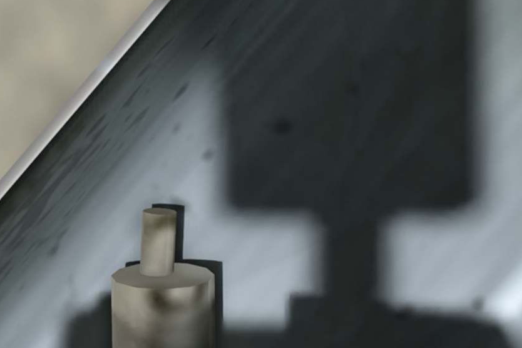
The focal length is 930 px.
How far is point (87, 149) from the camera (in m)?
0.135
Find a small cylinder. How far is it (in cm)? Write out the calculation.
Pixel: (154, 296)
Edges: (111, 280), (214, 279)
Apparent size = √((214 − 111)² + (280 − 279)²) = 103 px
Physical size ≈ 1.7 cm
Distance from the camera = focal length × physical size / apparent size = 930 × 1.7 / 103 = 15.3 cm
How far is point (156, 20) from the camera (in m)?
0.123
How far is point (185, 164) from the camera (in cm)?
16.5
